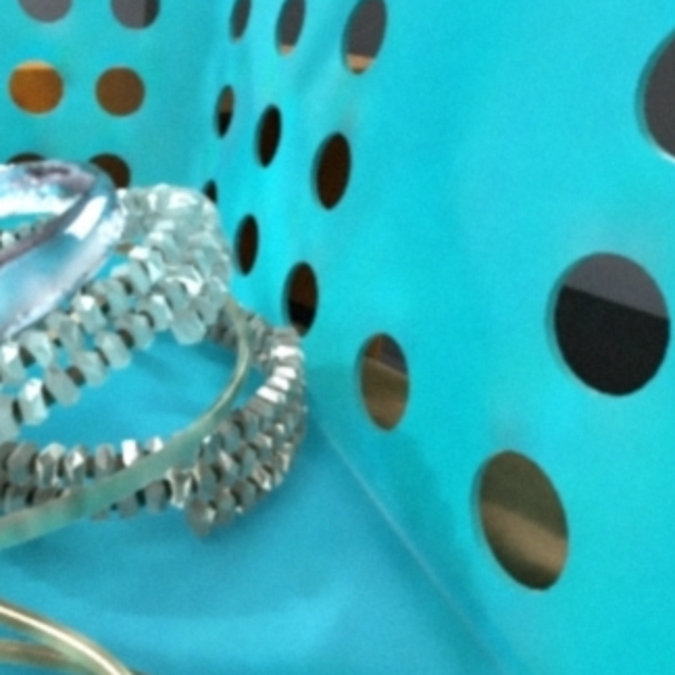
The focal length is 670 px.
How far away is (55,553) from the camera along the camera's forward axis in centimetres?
9.2

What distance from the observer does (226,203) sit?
0.552 feet

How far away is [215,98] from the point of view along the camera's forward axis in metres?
0.179

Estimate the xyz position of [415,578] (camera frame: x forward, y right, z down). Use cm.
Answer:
(9.8, 1.0, 3.0)

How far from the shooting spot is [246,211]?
157 millimetres

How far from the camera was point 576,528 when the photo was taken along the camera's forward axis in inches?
3.13

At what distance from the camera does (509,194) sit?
0.283ft

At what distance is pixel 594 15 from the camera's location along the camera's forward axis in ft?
0.244

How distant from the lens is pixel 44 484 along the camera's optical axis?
0.085 meters

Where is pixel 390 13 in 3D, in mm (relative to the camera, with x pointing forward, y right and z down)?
(108, 9, -57)
